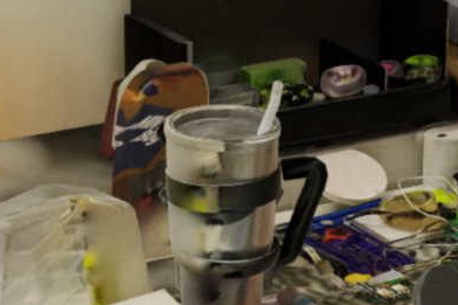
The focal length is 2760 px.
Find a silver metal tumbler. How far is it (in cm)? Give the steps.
Position in the image: (213, 288)
Edges: (171, 251), (302, 245)
Apparent span = √((302 - 171)² + (251 - 245)²) = 131 px
True span ≈ 12.6 cm
Depth = focal length × true span / apparent span = 2760 × 12.6 / 131 = 265.5 cm
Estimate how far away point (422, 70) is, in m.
2.934
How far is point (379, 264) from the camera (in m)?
2.724
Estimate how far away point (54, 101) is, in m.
2.941
